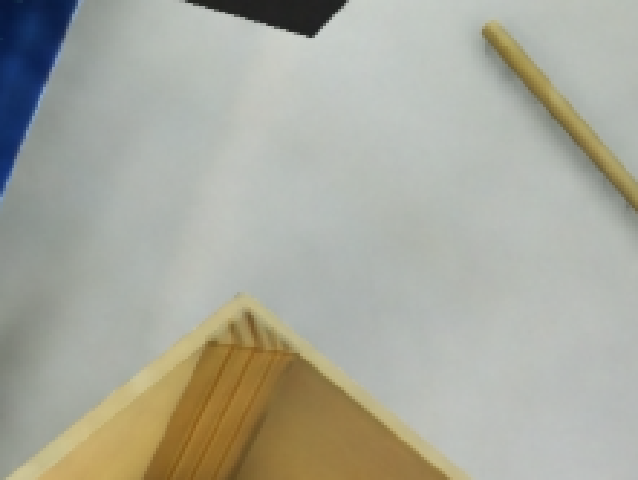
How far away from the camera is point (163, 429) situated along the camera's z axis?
74.5 cm

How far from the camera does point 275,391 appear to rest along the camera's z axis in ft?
2.429

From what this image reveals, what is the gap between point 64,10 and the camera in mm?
804

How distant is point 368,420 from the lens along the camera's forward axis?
28.65 inches

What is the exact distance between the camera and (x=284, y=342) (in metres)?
0.731

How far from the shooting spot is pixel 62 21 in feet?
2.628

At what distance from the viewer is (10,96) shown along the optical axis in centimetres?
77.9

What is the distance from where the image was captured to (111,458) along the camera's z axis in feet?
2.375
